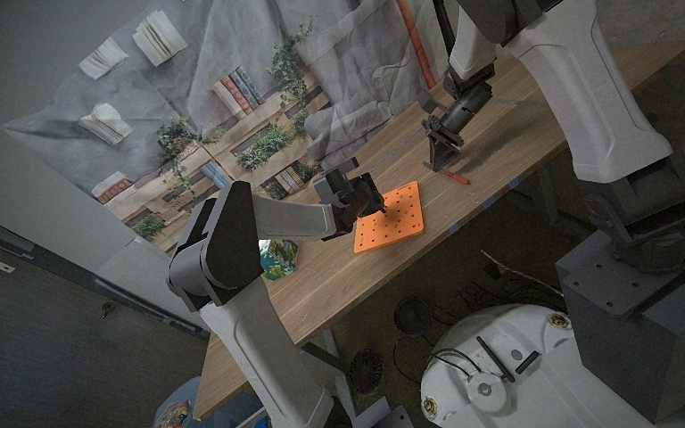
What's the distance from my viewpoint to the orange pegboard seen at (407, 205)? roughly 70.6cm
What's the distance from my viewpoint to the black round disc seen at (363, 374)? roughly 129.7cm
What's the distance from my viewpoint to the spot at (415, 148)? roughly 90.2cm
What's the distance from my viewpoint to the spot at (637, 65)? roughly 57.0cm
